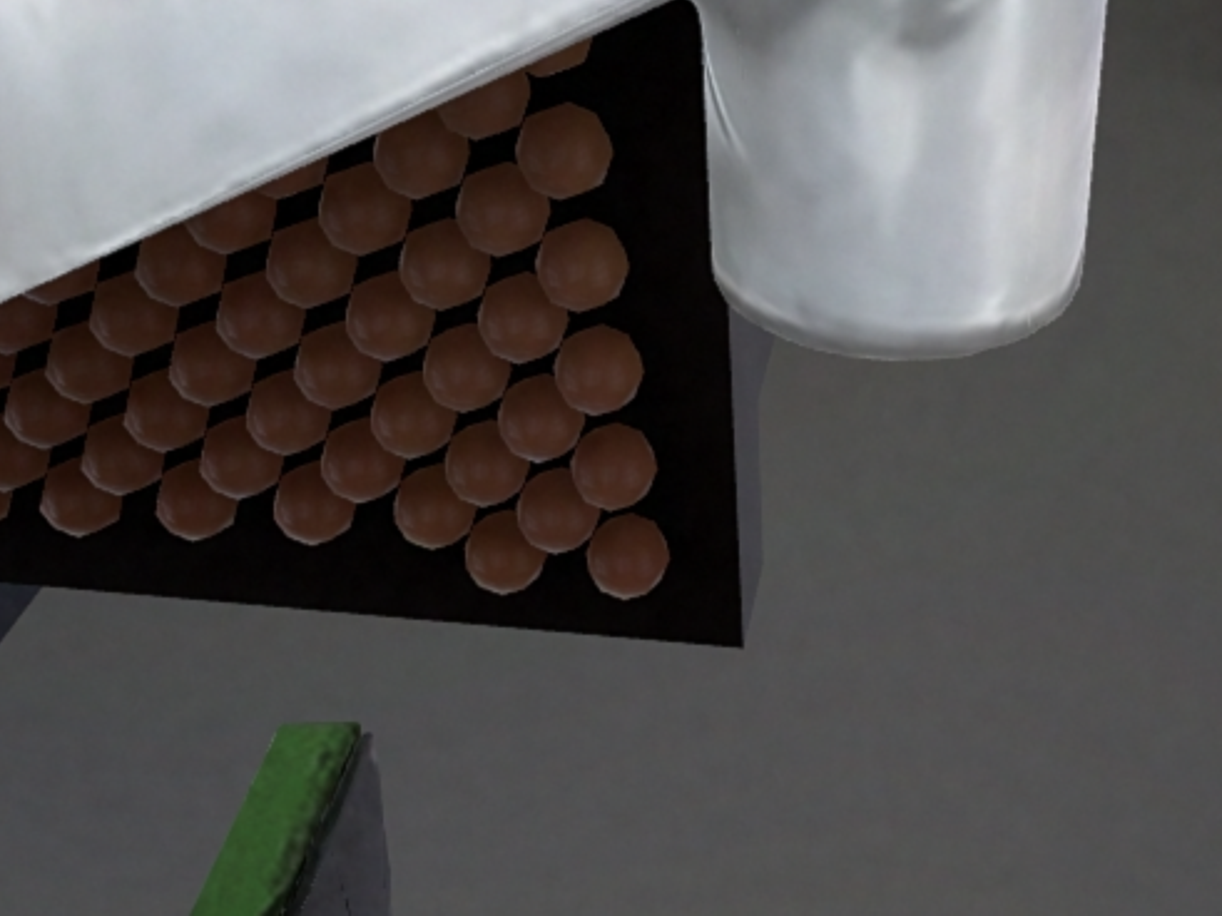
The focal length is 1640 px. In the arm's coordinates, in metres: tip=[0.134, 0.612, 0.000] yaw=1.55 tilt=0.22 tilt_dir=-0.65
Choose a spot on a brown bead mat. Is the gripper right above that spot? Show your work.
Brown bead mat: pixel (140, 317)
Where the gripper would land: (896, 291)
Gap right in the image ≈ -0.168 m
Gap up in the image ≈ -0.067 m
Image right, in the arm's axes = (cos(yaw), sin(yaw)) = (cos(1.55), sin(1.55)) = (0.021, 1.000)
Image up, in the arm's axes = (-sin(yaw), cos(yaw)) = (-1.000, 0.021)
Move = gap right × image right + gap up × image up = -0.168 × (0.021, 1.000) + (-0.067) × (-1.000, 0.021) = (0.063, -0.169) m
New position = tip + move = (0.134, 0.612) + (0.063, -0.169) = (0.197, 0.443) m
Length of the move = √(0.063² + (-0.169)²) = 0.180 m
Lined up (within 0.02 m)? 0.180 ≥ 0.02, so no
